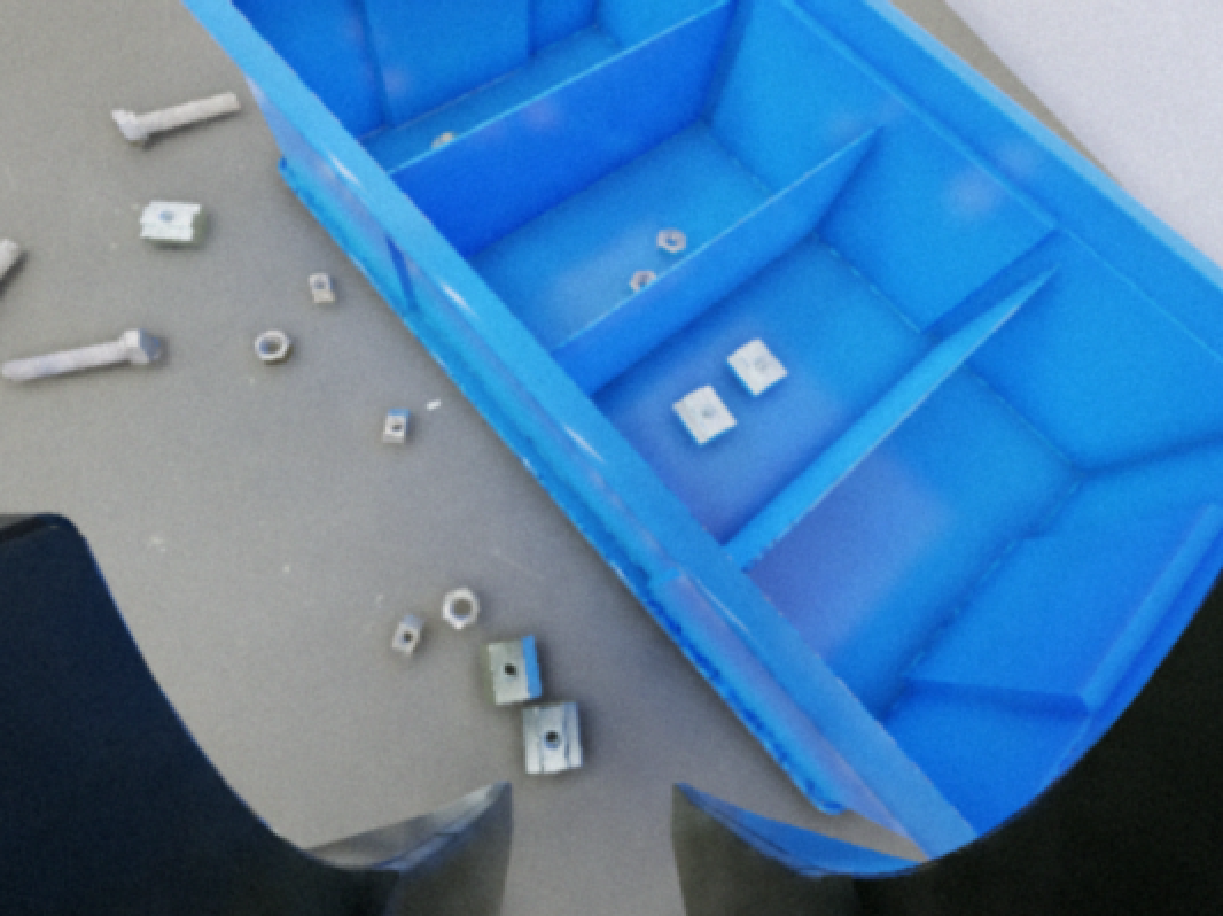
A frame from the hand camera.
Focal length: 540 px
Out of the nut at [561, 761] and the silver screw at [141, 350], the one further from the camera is the silver screw.
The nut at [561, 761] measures 19 millimetres across.
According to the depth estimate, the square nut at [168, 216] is 224 millimetres from the camera.
